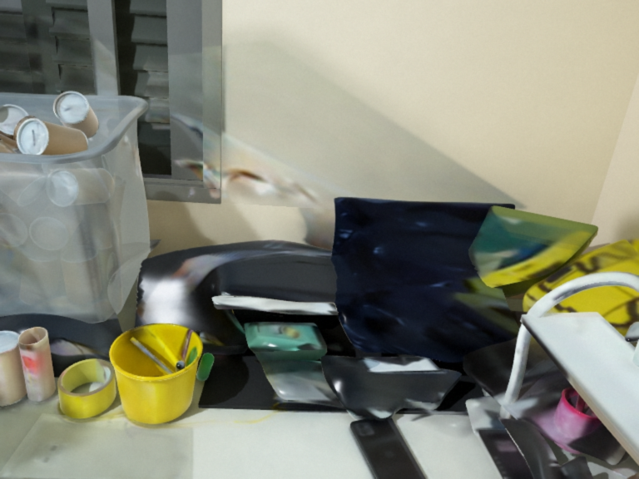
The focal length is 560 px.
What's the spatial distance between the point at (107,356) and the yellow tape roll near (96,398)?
4.3 in
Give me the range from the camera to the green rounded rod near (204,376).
39.5 in
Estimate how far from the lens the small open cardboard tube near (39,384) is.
36.8 in
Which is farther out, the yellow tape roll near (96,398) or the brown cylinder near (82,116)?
the brown cylinder
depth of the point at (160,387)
34.4 in
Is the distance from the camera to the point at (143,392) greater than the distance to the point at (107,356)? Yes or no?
no
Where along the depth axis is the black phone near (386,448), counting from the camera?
35.6 in
